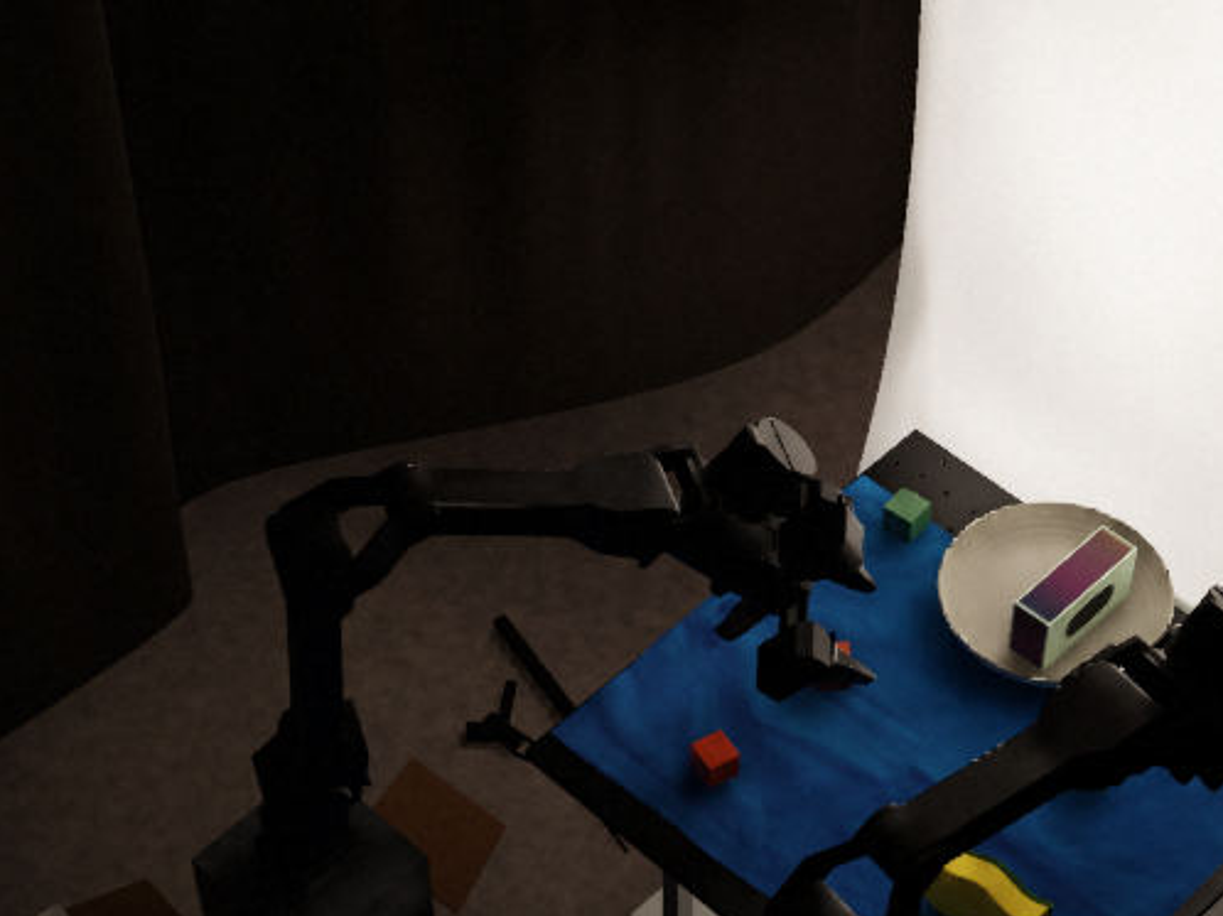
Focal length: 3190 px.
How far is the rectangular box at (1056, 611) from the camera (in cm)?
267.5
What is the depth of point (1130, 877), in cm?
257.1
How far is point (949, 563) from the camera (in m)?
2.763
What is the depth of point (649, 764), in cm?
267.4
